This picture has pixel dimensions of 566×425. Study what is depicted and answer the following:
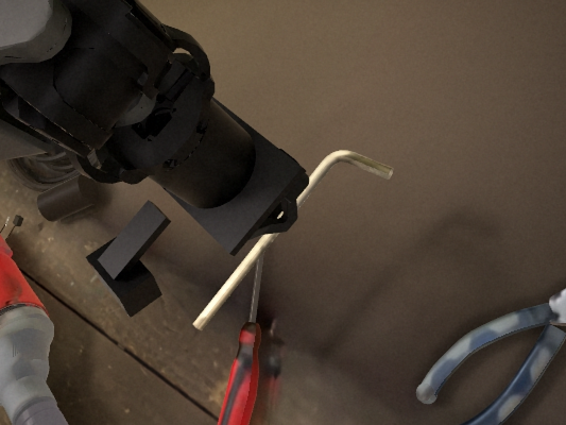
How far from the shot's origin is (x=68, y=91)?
0.296m

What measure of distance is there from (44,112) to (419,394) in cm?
33.2

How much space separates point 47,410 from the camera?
23.36 inches

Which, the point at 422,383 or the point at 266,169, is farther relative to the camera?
the point at 422,383

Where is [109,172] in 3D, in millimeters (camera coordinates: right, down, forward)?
(-89, -20, 350)

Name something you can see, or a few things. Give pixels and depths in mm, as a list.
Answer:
- hex key (218, 304): 503 mm
- black cylinder (62, 203): 700 mm
- grey gear case (9, 360): 615 mm

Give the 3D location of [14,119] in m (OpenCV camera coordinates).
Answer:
(-0.147, -0.051, 0.372)

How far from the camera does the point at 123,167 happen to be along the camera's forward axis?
35.4 cm

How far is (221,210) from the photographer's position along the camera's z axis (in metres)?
0.406

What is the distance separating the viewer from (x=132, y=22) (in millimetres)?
291

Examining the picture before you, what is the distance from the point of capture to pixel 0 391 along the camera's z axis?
61.0 cm

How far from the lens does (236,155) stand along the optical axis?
1.276 feet

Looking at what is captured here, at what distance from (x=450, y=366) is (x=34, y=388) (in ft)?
1.193

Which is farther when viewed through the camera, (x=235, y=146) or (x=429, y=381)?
(x=429, y=381)

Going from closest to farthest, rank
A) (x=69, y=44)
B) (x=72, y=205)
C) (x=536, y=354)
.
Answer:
(x=69, y=44)
(x=536, y=354)
(x=72, y=205)

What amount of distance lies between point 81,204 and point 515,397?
0.454m

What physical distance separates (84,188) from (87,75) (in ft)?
1.383

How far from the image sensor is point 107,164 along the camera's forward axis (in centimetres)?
35.7
